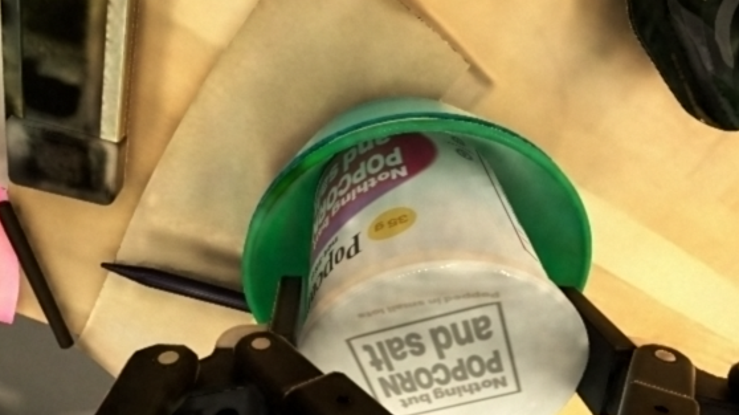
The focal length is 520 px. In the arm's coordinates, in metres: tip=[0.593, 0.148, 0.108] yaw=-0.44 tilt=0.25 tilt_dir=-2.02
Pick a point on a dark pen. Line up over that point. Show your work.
Dark pen: at (134, 272)
Spot straight below the gripper: (406, 217)
Error right in the image: about -0.117 m
Error up in the image: about -0.042 m
Image right, in the arm's axes = (cos(yaw), sin(yaw)) = (cos(-0.44), sin(-0.44)) = (0.905, -0.426)
Image up, in the arm's axes = (-sin(yaw), cos(yaw)) = (0.426, 0.905)
Move = error right * image right + error up * image up = -0.117 * (0.905, -0.426) + (-0.042) * (0.426, 0.905) = (-0.124, 0.012) m
New position = tip + move = (0.593, 0.148) + (-0.124, 0.012) = (0.469, 0.160) m
Length of the move = sqrt((-0.124)^2 + 0.012^2) = 0.125 m
Already lined up (within 0.02 m)? 0.125 >= 0.02, so no
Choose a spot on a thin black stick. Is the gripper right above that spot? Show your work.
Thin black stick: at (15, 235)
Spot straight below the gripper: (406, 217)
Error right in the image: about -0.166 m
Error up in the image: about -0.026 m
Image right, in the arm's axes = (cos(yaw), sin(yaw)) = (cos(-0.44), sin(-0.44)) = (0.905, -0.426)
Image up, in the arm's axes = (-sin(yaw), cos(yaw)) = (0.426, 0.905)
Move = error right * image right + error up * image up = -0.166 * (0.905, -0.426) + (-0.026) * (0.426, 0.905) = (-0.161, 0.047) m
New position = tip + move = (0.593, 0.148) + (-0.161, 0.047) = (0.432, 0.195) m
Length of the move = sqrt((-0.161)^2 + 0.047^2) = 0.168 m
Lined up (within 0.02 m)? 0.168 >= 0.02, so no
